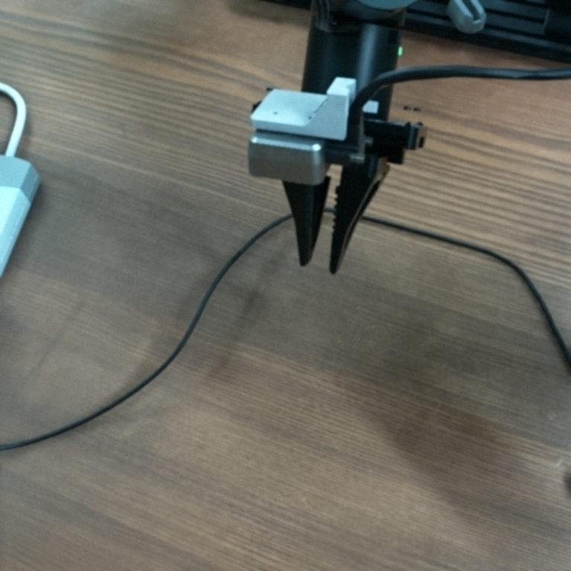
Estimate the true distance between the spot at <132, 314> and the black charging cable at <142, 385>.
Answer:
~71 mm
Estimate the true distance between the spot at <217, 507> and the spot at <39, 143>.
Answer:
~372 mm
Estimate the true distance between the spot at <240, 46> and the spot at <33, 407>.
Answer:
~388 mm
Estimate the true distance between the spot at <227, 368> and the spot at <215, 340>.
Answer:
~25 mm
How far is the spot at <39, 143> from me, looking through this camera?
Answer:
That's 683 mm.
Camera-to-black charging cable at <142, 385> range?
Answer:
544 mm from the camera.
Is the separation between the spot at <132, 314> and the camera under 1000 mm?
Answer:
Yes
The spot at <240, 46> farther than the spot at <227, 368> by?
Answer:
It's 160 mm deeper.
